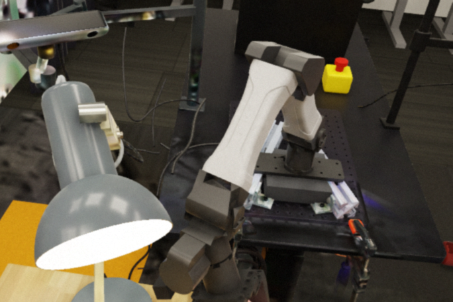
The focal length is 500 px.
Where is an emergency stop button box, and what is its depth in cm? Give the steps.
Pixel: (338, 78)
Endpoints: (337, 57), (337, 92)
Size in the image = 92 - 57 = 35 px
Physical size: about 10.2 cm
Distance from the camera = focal length * physical size / size in the image = 500 * 10.2 / 35 = 145.7 cm
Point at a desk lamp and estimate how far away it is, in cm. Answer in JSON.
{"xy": [99, 217], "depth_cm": 42.5}
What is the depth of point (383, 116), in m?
1.412
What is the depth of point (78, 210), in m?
0.430
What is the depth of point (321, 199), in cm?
107.4
